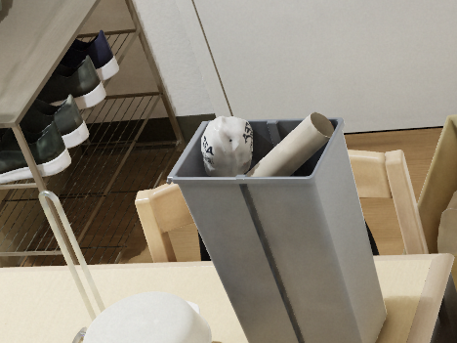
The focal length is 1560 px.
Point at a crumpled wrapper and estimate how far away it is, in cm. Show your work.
Pixel: (222, 145)
Opposite edges: (201, 146), (252, 146)
Apparent size = 252 - 201 = 51 px
Actual size ≈ 7.4 cm
Distance from the camera = focal length * actual size / apparent size = 1560 * 7.4 / 51 = 226.4 cm
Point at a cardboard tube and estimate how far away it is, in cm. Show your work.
Pixel: (285, 154)
Opposite edges: (281, 140), (303, 164)
Apparent size = sqrt((303 - 281)^2 + (164 - 140)^2) = 33 px
Actual size ≈ 4.4 cm
Distance from the camera = focal length * actual size / apparent size = 1560 * 4.4 / 33 = 208.0 cm
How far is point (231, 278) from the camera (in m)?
2.279
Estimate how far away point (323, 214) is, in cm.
213.0
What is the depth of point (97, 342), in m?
2.293
